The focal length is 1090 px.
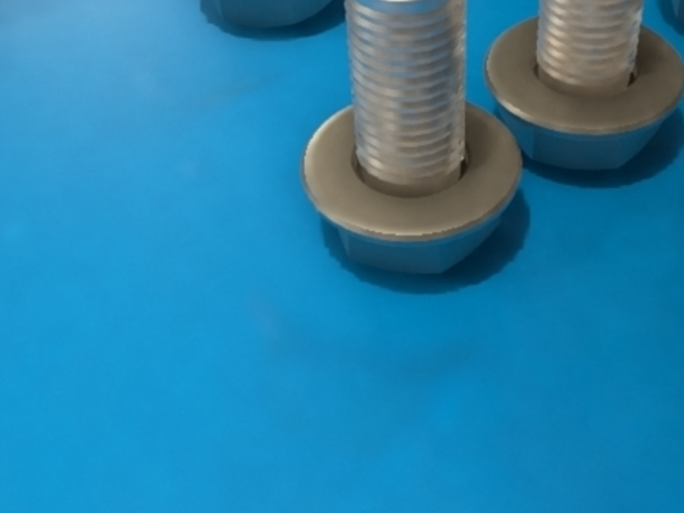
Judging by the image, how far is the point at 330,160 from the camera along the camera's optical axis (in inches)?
6.37

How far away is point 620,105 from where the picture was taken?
166mm

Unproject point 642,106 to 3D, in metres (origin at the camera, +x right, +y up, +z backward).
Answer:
(0.047, 0.023, -0.165)

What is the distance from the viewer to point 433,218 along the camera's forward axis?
152mm

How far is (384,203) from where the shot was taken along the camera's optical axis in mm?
155

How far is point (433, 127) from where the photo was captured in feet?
0.48

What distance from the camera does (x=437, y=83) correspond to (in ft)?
0.47

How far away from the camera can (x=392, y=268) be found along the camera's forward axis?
0.16 meters

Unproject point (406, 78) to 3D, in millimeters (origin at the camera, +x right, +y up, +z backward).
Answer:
(9, 23, -141)

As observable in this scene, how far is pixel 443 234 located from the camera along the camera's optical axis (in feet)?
0.49

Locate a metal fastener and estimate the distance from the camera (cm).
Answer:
[392,218], 15.3 cm
